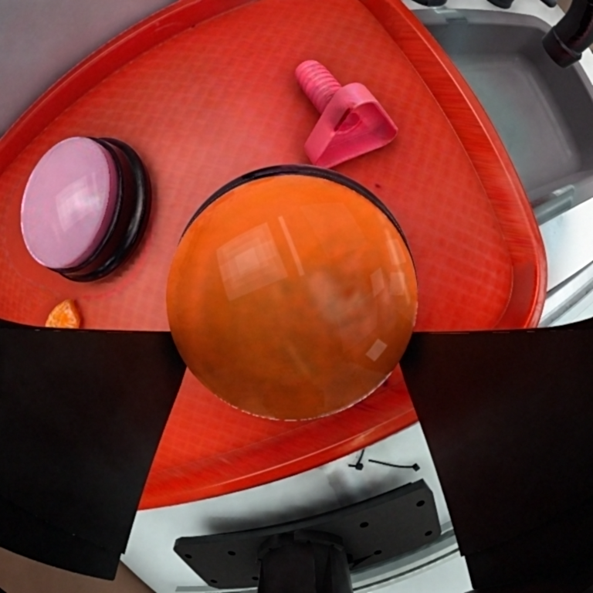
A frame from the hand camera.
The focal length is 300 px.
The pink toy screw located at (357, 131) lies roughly 0.115 m from the fingertips.
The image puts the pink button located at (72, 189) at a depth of 0.110 m.
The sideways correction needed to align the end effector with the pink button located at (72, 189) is 0.105 m to the left.
